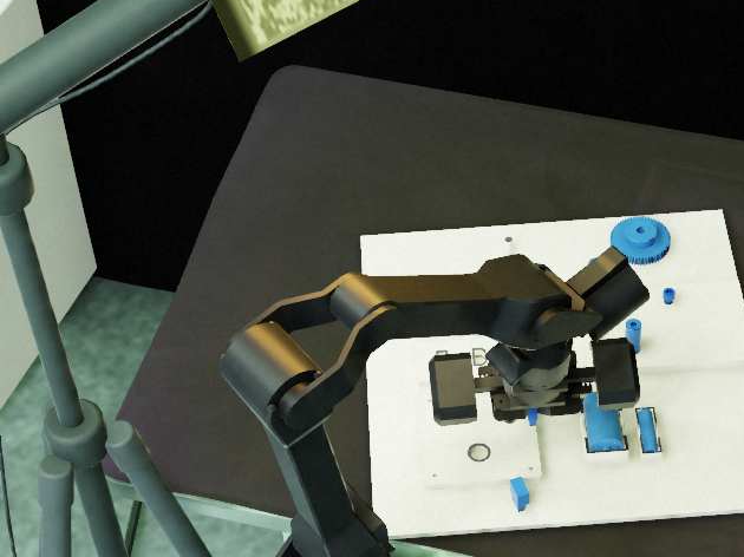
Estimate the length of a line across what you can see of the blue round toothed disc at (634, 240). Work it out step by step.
Actual size ≈ 6.2 cm
Opposite edges: (610, 240), (670, 240)
Apparent size = 670 - 610 = 60 px
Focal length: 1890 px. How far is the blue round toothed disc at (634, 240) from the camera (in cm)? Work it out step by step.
Depth = focal length * actual size / apparent size = 1890 * 6.2 / 60 = 195.3 cm
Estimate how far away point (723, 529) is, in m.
1.741
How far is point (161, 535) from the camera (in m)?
2.692
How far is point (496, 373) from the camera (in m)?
1.707
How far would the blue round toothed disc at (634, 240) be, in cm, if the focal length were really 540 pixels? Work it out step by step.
Depth = focal length * actual size / apparent size = 540 * 6.2 / 60 = 55.8 cm
